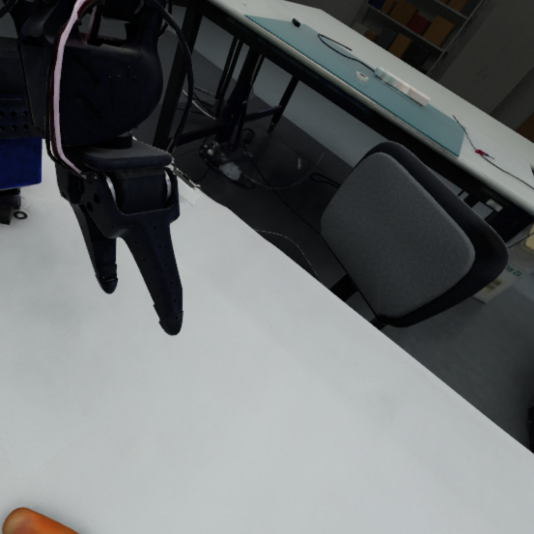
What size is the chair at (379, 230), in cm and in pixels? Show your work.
Actual size ≈ 48.5 cm
Endpoints: (337, 190), (458, 304)
Apparent size = √((458 - 337)² + (304 - 190)²) = 166 px
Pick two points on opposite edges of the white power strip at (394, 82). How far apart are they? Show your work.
Actual size ≈ 25.8 cm
Endpoints: (375, 70), (427, 103)
Apparent size = √((427 - 375)² + (103 - 70)²) = 62 px
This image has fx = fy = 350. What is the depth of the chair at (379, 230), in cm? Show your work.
Distance = focal length × actual size / apparent size = 350 × 48.5 / 166 = 102.3 cm
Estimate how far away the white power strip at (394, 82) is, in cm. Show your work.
Distance = focal length × actual size / apparent size = 350 × 25.8 / 62 = 145.6 cm
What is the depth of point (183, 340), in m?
0.30
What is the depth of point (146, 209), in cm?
18.8
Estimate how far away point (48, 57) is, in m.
0.14
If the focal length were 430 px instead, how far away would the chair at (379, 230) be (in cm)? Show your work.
Distance = focal length × actual size / apparent size = 430 × 48.5 / 166 = 125.6 cm
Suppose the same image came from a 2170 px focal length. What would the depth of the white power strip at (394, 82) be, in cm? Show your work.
Distance = focal length × actual size / apparent size = 2170 × 25.8 / 62 = 903.0 cm
